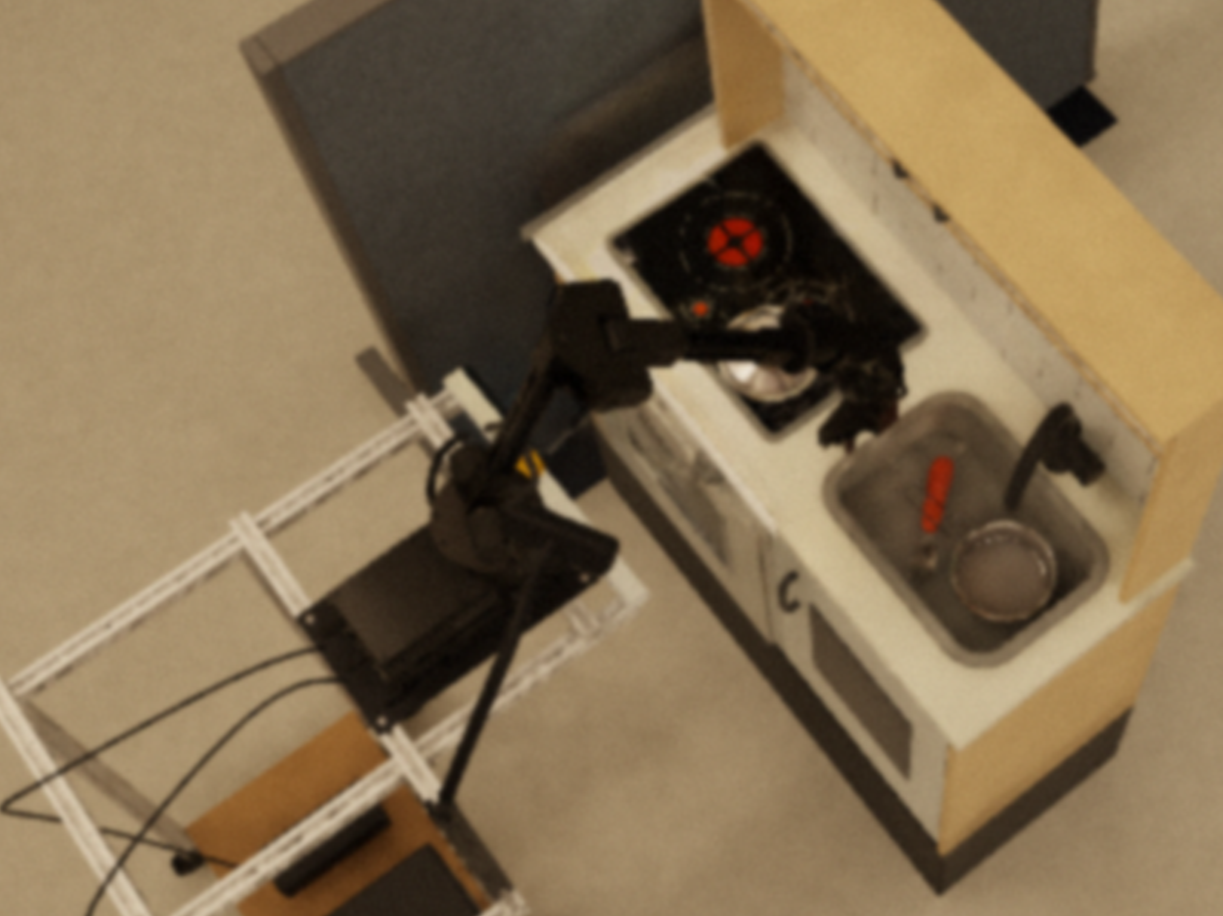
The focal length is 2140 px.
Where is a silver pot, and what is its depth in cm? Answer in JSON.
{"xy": [982, 574], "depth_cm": 202.1}
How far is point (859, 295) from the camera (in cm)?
207.4
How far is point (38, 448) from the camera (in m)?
2.738
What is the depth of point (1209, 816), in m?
2.546
